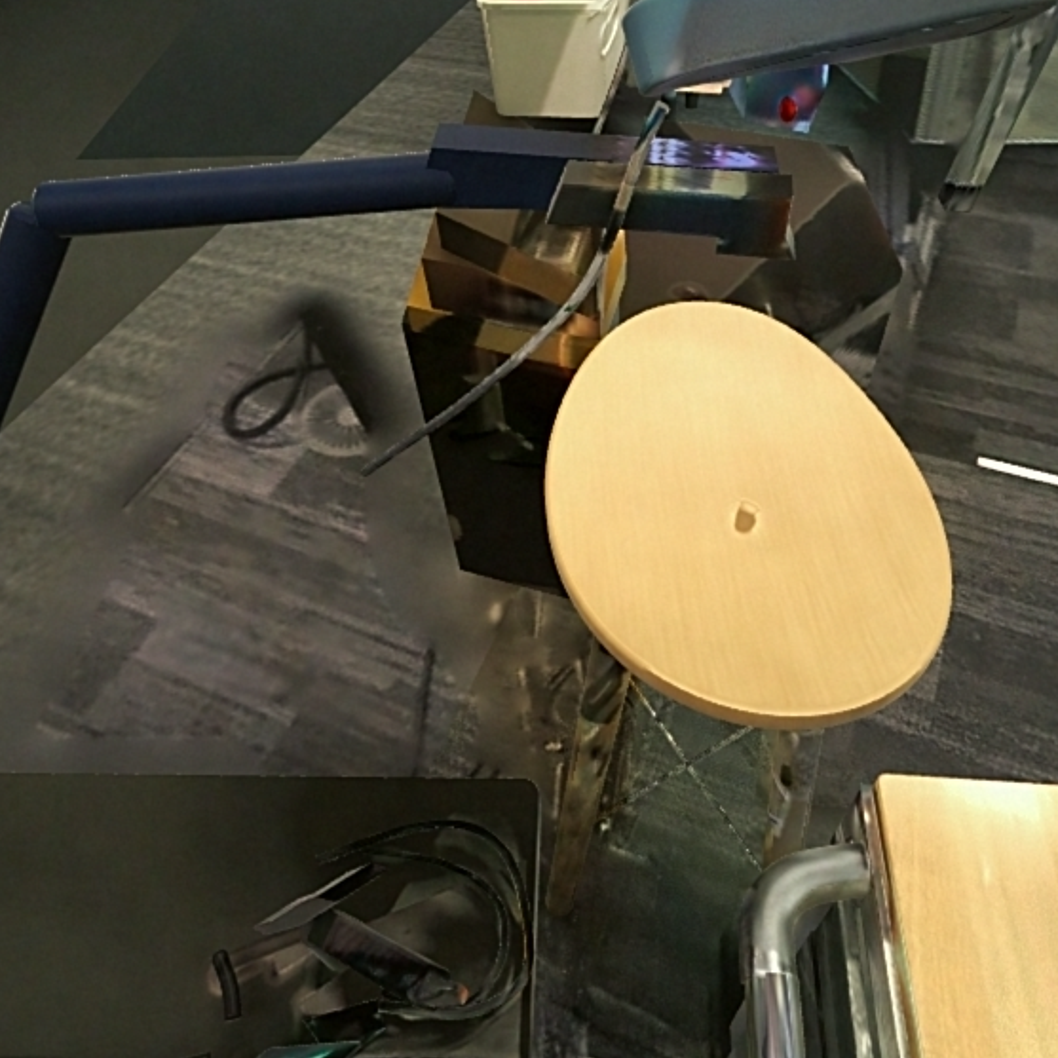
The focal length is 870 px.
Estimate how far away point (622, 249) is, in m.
1.111
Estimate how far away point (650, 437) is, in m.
0.750
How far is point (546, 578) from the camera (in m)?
1.451
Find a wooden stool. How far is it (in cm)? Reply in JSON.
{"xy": [711, 437], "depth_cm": 74.6}
